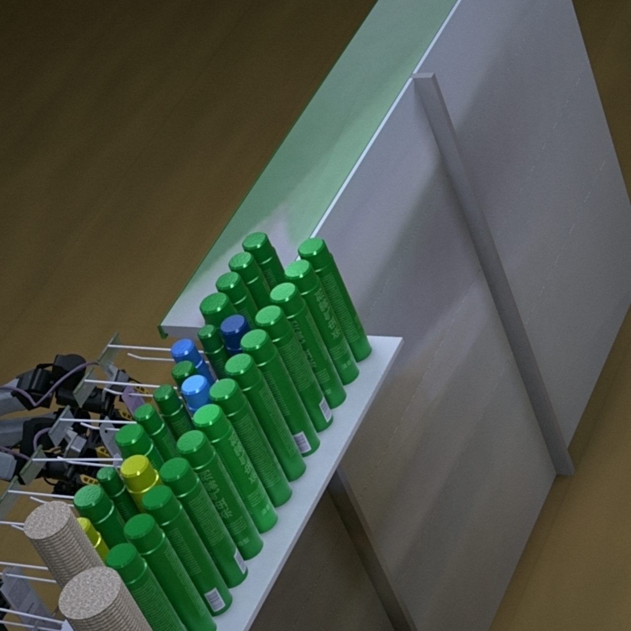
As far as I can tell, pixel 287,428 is 10.7 feet from the camera.
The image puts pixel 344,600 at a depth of 13.3 feet.
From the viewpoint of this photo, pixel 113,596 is 8.5 feet away.
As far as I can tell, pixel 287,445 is 10.7 feet from the camera.
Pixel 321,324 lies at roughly 11.0 feet from the camera.
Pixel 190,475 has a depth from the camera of 9.8 feet.
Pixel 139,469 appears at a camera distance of 9.9 feet.
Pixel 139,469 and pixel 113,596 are 1.5 feet apart.
